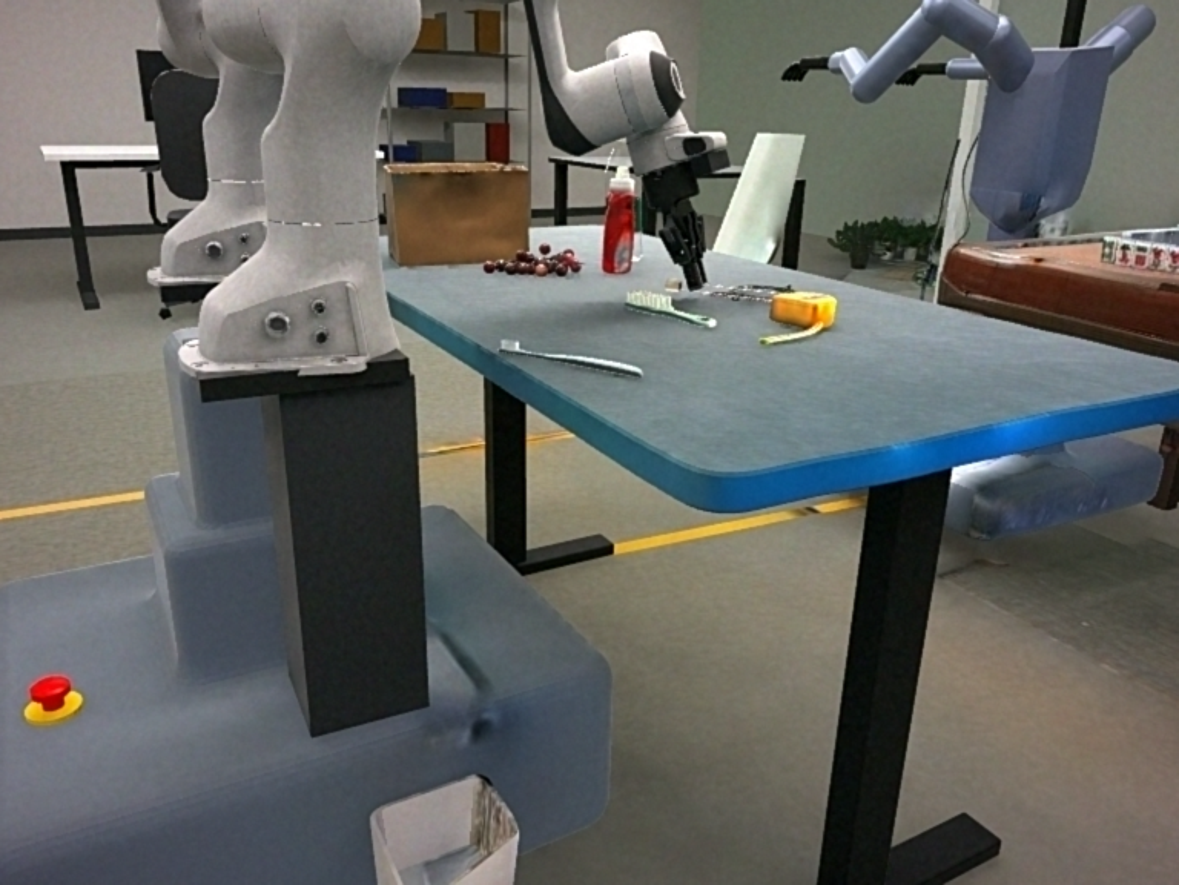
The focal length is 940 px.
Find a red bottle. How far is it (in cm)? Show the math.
Position in the image: (624, 231)
Edge pixels: (617, 193), (617, 273)
Size in pixels = 273 - 193 = 80 px
Actual size: about 12.8 cm
Distance from the camera = focal length * actual size / size in pixels = 940 * 12.8 / 80 = 150.4 cm
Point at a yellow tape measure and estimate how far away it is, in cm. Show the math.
Position in the image: (788, 306)
Edge pixels: (770, 319), (834, 311)
Size in pixels = sqrt((834 - 770)^2 + (319 - 311)^2) = 64 px
Actual size: about 8.3 cm
Distance from the camera = focal length * actual size / size in pixels = 940 * 8.3 / 64 = 121.9 cm
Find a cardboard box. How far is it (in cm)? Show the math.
Position in the image: (482, 228)
Edge pixels: (387, 216), (527, 210)
Size in pixels = sqrt((527 - 387)^2 + (216 - 210)^2) = 140 px
Actual size: about 24.5 cm
Distance from the camera = focal length * actual size / size in pixels = 940 * 24.5 / 140 = 164.5 cm
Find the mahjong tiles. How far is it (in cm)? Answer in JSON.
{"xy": [1129, 255], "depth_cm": 177.7}
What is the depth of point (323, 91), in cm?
86.7
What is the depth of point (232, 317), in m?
0.914
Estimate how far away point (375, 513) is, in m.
1.028
